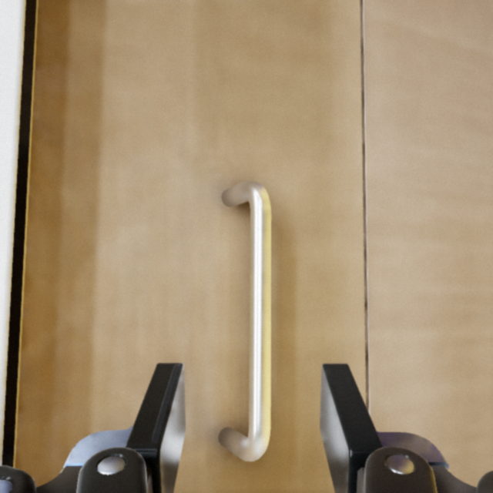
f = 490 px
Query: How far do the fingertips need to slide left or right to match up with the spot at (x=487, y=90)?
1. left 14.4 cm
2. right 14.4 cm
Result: 2.
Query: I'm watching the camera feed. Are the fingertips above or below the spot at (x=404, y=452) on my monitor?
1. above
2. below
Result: 1.
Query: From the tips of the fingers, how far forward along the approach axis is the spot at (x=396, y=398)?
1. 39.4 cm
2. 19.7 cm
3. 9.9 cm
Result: 3.
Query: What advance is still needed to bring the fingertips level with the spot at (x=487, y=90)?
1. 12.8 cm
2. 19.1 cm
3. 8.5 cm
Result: 2.
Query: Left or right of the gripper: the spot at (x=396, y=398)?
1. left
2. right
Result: 2.
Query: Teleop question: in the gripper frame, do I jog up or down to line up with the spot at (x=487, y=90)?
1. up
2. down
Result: 1.
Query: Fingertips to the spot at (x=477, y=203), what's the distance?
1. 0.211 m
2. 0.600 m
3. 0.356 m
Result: 1.
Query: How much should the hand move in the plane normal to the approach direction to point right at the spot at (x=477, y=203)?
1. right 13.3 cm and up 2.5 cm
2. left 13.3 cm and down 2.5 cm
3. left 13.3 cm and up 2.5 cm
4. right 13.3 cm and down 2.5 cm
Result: 1.
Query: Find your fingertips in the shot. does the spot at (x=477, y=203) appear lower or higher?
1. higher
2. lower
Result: 1.
